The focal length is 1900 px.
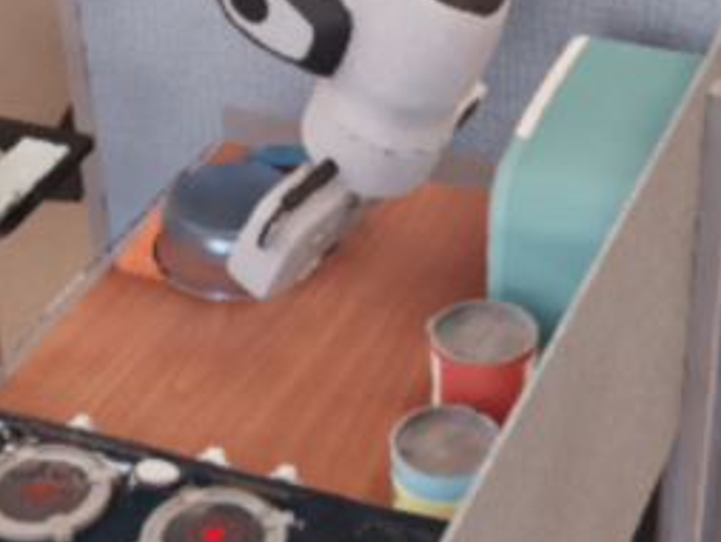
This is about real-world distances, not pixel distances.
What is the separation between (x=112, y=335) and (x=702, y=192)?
41.1cm

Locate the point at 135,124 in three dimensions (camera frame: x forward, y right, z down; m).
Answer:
(1.747, -0.205, -0.134)

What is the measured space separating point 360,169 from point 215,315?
0.690ft

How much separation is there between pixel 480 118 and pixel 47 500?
0.546 meters

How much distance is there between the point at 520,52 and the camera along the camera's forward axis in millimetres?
1441

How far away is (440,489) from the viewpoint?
43.08 inches

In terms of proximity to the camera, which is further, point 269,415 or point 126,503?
point 269,415

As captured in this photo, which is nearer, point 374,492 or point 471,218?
point 374,492

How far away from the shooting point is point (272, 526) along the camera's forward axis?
1071 millimetres

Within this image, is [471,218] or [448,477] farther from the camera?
[471,218]

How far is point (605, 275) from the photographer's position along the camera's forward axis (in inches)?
40.39

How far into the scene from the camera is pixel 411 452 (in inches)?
44.01

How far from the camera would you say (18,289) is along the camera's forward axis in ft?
8.556

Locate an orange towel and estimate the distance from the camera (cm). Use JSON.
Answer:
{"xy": [143, 246], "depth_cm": 137.9}

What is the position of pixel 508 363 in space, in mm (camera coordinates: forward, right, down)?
(1137, 89, 56)

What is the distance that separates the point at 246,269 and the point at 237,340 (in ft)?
0.389

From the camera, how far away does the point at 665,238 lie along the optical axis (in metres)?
1.164

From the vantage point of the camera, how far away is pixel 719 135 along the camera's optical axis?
120.8cm
